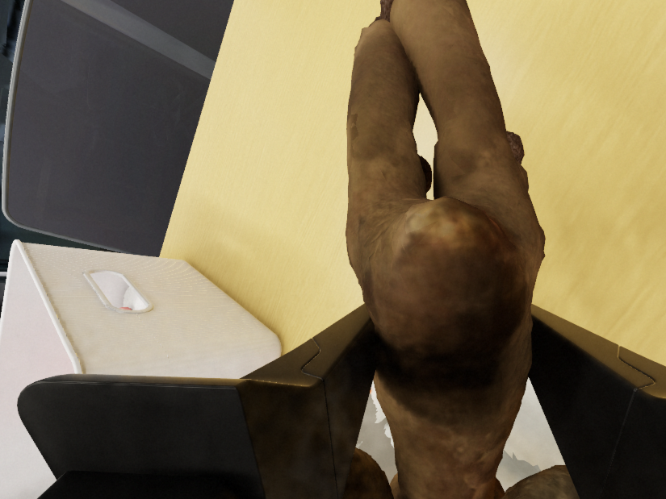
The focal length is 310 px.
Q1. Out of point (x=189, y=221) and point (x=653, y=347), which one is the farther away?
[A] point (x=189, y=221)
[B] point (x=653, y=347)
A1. A

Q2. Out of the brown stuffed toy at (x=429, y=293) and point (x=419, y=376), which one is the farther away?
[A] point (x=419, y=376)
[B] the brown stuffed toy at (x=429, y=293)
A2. A

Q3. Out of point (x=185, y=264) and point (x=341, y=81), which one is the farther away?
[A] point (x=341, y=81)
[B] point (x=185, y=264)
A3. B

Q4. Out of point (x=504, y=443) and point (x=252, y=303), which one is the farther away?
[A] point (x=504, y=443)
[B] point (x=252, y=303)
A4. B

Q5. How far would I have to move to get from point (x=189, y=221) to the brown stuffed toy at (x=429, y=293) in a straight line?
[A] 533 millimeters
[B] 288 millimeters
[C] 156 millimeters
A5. A

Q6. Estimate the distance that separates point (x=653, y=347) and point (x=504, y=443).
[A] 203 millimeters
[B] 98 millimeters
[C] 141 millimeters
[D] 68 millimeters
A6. C

